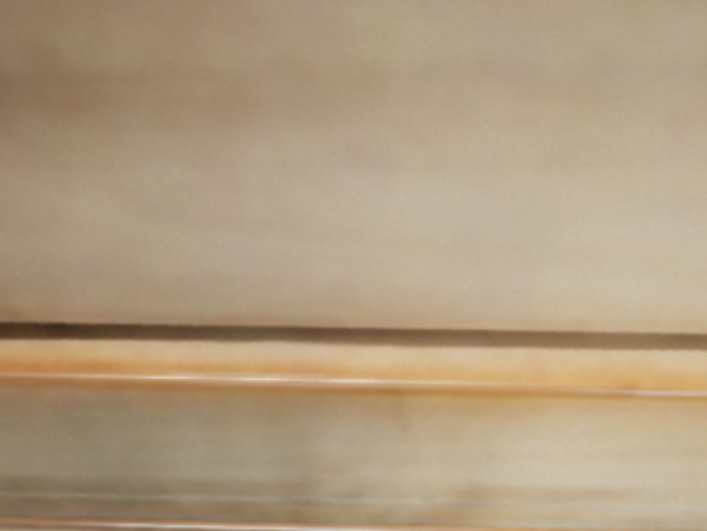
How far away from the viewer does the spot at pixel (x=49, y=340) sit?
Answer:
100 millimetres
I'd like to know which is nearer the camera: the spot at pixel (x=349, y=454) or the spot at pixel (x=558, y=177).
Answer:
The spot at pixel (x=558, y=177)
The spot at pixel (x=49, y=340) and the spot at pixel (x=125, y=346): distance?
Answer:
10 millimetres
Compute the depth of the spot at pixel (x=481, y=53) in camera coordinates.
Answer:
66 millimetres
Where along the depth axis is the spot at pixel (x=683, y=339), counting from the camera?
Answer:
99 millimetres
